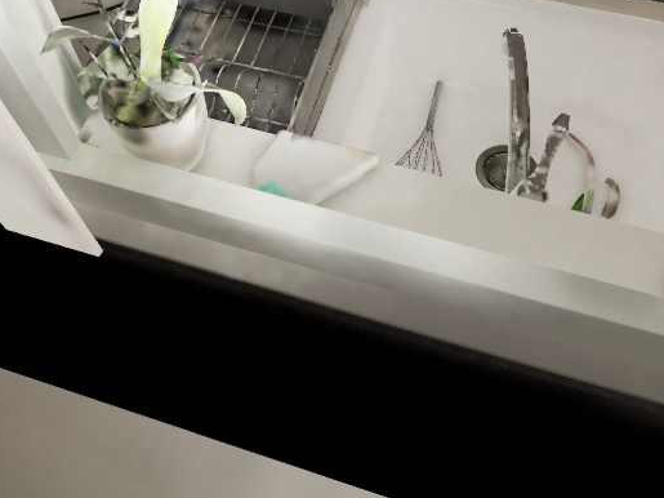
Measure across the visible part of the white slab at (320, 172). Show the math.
Physical span ≈ 9.8 cm
Endpoints: (260, 157), (354, 181)
Span in pixels = √((354 - 260)² + (181 - 157)²) = 97 px
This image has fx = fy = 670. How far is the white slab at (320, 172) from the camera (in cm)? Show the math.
Distance = focal length × physical span / span in pixels = 670 × 9.8 / 97 = 67.7 cm
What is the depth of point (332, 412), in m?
1.019
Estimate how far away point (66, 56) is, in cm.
66.4
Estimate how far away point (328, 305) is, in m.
0.614
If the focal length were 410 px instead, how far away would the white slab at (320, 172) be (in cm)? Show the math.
Distance = focal length × physical span / span in pixels = 410 × 9.8 / 97 = 41.4 cm
